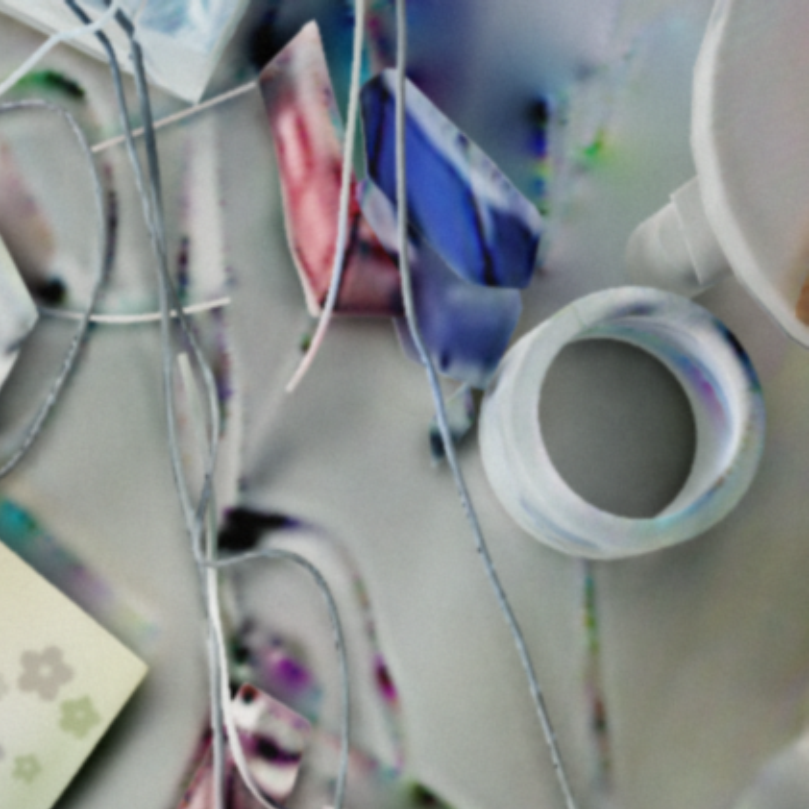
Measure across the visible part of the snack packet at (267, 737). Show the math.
Actual size ≈ 2.8 cm
Opposite edges: (249, 768), (287, 707)
Size in the image = √((287 − 249)² + (768 − 707)²) = 72 px
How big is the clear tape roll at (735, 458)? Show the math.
Actual size ≈ 11.0 cm
Opposite edges: (484, 468), (756, 377)
Size in the image = √((756 − 484)² + (468 − 377)²) = 287 px
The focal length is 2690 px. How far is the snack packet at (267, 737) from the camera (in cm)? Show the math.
Depth = focal length × actual size ÷ size in the image = 2690 × 2.8 ÷ 72 = 104.6 cm
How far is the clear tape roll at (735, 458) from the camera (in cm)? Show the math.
Depth = focal length × actual size ÷ size in the image = 2690 × 11.0 ÷ 287 = 103.1 cm
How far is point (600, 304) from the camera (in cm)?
102.1
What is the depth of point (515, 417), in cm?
101.1
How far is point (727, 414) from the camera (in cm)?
103.5
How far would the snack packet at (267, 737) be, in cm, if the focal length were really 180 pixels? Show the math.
Depth = focal length × actual size ÷ size in the image = 180 × 2.8 ÷ 72 = 7.0 cm
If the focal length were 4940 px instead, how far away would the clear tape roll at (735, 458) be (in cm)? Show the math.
Depth = focal length × actual size ÷ size in the image = 4940 × 11.0 ÷ 287 = 189.3 cm
